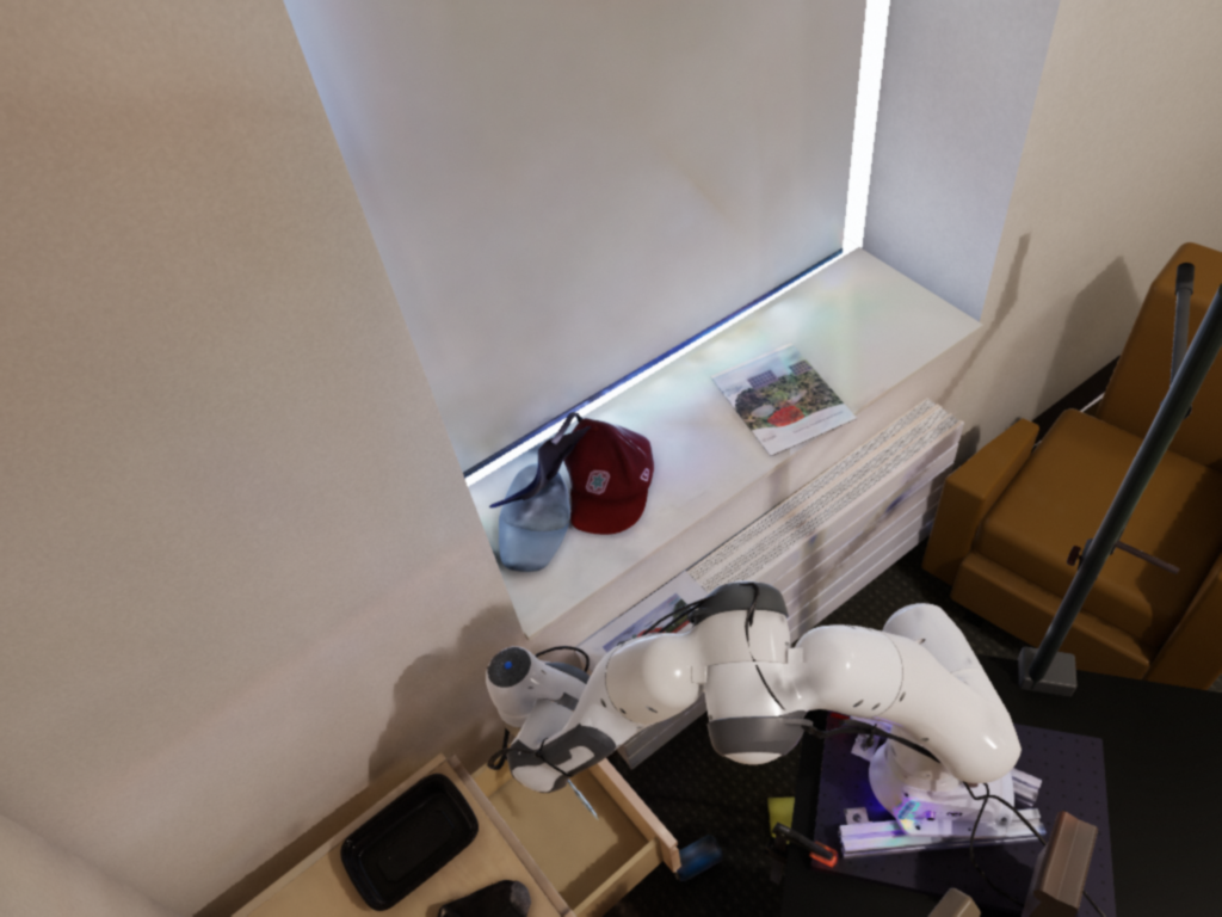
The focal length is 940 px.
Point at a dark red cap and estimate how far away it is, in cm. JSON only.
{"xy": [609, 508], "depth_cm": 199.4}
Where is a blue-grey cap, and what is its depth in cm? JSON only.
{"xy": [536, 536], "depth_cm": 195.1}
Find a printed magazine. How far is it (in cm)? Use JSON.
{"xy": [779, 395], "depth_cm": 215.9}
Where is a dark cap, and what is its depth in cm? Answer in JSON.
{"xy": [565, 443], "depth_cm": 200.4}
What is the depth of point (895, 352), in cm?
220.8
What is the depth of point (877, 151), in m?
2.22
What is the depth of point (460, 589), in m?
1.64
